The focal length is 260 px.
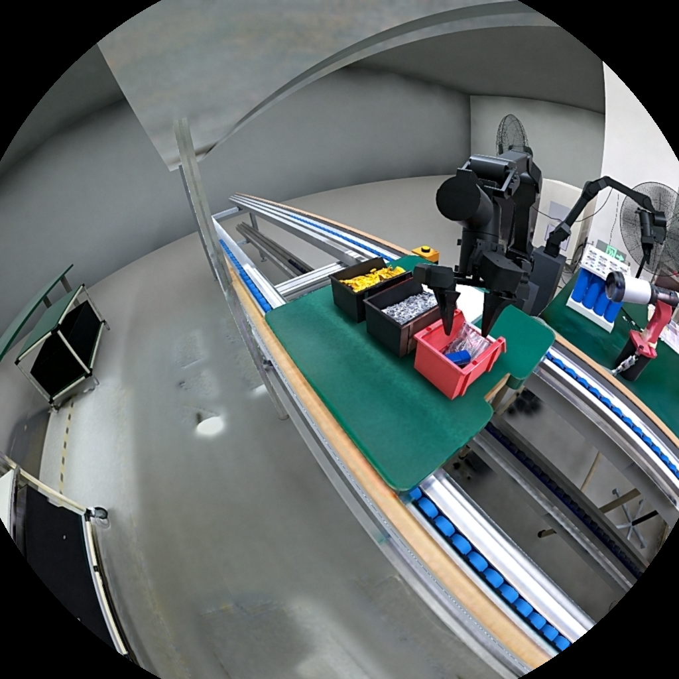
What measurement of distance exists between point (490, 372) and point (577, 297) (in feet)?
1.65

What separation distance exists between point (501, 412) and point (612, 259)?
31.71 inches

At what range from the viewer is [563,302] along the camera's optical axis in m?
0.61

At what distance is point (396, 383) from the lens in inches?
16.71

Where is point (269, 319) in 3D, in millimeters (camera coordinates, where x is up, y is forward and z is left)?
(45, 593, 161)

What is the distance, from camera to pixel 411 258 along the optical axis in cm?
75.3

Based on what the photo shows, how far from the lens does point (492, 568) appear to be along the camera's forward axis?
0.21m

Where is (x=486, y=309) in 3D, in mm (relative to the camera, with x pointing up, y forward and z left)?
(48, 377, -235)

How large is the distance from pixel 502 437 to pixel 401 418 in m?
0.55

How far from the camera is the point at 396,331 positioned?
434mm

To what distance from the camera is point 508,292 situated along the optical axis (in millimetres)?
348

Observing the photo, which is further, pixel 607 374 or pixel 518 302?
pixel 518 302

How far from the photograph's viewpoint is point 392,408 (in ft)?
1.28

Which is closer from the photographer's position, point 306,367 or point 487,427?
point 306,367

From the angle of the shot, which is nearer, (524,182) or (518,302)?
(524,182)

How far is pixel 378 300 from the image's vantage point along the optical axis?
1.621 ft

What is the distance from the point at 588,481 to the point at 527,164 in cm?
123.4
